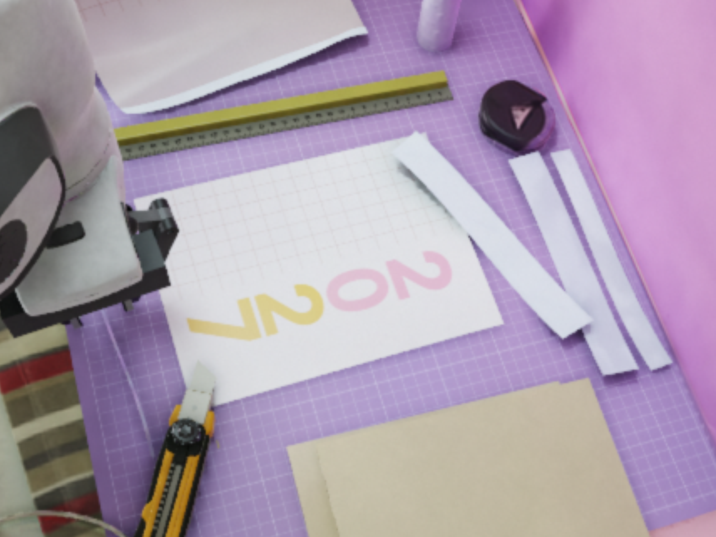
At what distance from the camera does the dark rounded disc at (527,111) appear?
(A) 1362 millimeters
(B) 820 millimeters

(B)

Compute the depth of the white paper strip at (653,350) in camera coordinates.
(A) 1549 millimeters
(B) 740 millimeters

(B)

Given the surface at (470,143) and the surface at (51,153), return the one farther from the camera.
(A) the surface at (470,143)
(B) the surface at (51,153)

(A)

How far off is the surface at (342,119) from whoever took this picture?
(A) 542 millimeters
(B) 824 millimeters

(B)

